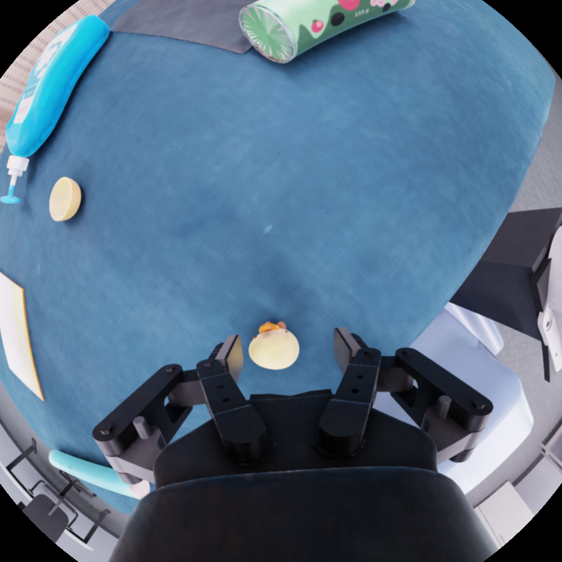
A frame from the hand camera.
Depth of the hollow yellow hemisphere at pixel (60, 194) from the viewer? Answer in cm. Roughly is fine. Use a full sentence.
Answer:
From the look of it, the hollow yellow hemisphere at pixel (60, 194) is 17 cm from the camera.
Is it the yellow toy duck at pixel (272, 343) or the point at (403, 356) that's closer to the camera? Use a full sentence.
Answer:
Of the yellow toy duck at pixel (272, 343) and the point at (403, 356), nearest the camera position is the point at (403, 356).
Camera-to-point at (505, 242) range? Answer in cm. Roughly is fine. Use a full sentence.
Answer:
Measured from the camera, the point at (505, 242) is 24 cm away.
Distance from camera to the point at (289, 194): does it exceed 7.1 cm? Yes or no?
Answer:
yes
